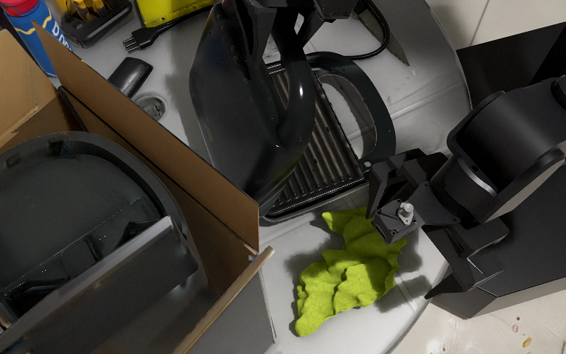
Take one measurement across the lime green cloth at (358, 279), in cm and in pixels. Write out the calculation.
Real size ≈ 9.1 cm
Edge pixels: (313, 263), (388, 291)
Apparent size = √((388 - 313)² + (291 - 263)²) = 80 px
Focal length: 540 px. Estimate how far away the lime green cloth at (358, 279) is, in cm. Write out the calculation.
Depth = focal length × real size / apparent size = 540 × 9.1 / 80 = 61.4 cm
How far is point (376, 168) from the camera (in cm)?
53.3
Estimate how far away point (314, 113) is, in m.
0.516
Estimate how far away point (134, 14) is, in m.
0.853
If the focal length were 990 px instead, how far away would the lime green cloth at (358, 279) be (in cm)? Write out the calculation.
Depth = focal length × real size / apparent size = 990 × 9.1 / 80 = 112.6 cm
